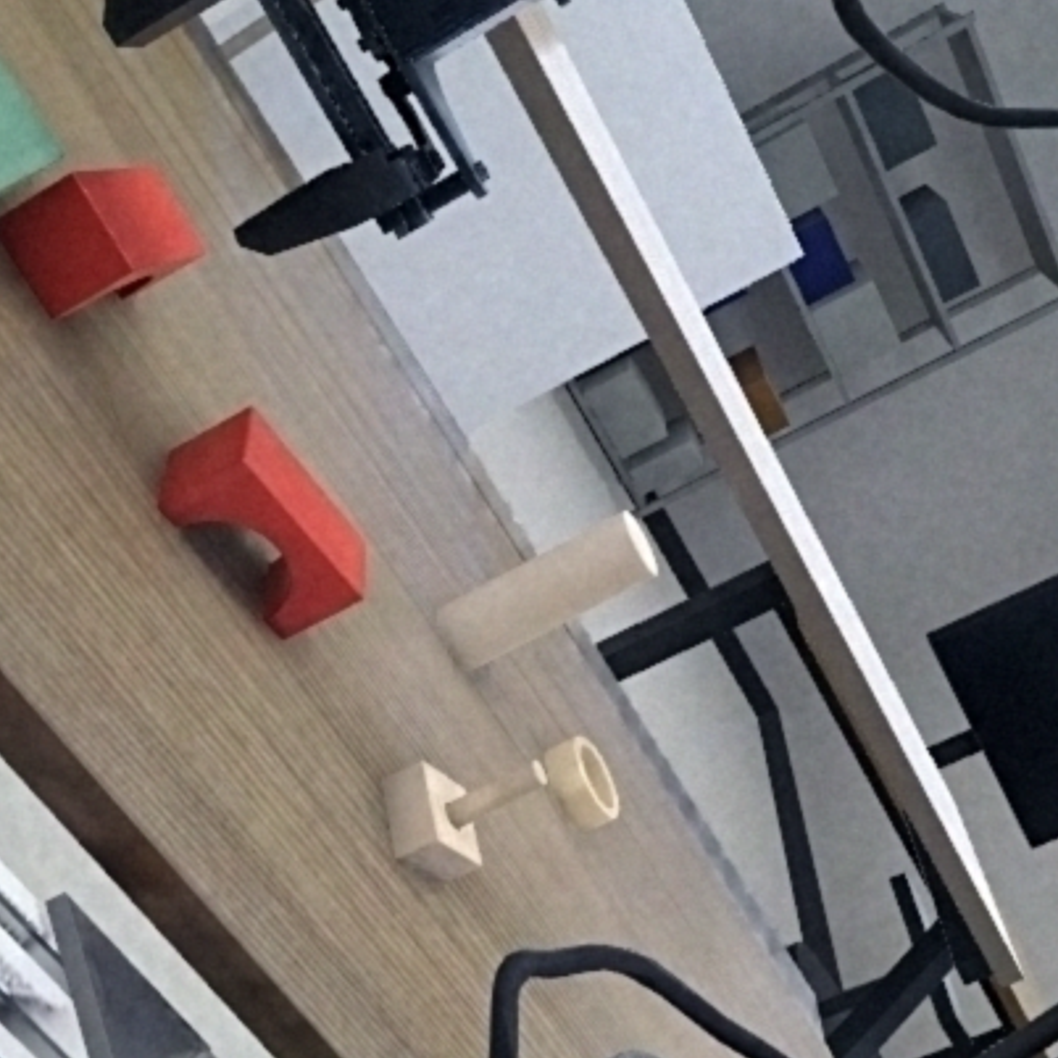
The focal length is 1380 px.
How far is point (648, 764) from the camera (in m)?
0.799
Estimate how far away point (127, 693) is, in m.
0.342
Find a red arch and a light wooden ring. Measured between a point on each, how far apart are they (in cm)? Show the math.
Red arch: at (293, 501), depth ≈ 40.9 cm
Light wooden ring: at (590, 798), depth ≈ 61.3 cm
Difference in the image plane ≈ 14.3 cm
Depth difference = 61.3 − 40.9 = 20.4 cm
Straight-line distance = √(difference in the image plane² + depth difference²) = √(14.3² + 20.4²) = 24.9 cm
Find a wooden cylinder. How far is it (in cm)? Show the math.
Location: (564, 580)
Opposite edges: (445, 644), (646, 539)
Apparent size = √((646 − 445)² + (644 − 539)²) = 227 px
Real size ≈ 9.3 cm
Depth = focal length × real size / apparent size = 1380 × 9.3 / 227 = 56.5 cm
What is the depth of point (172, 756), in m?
0.348
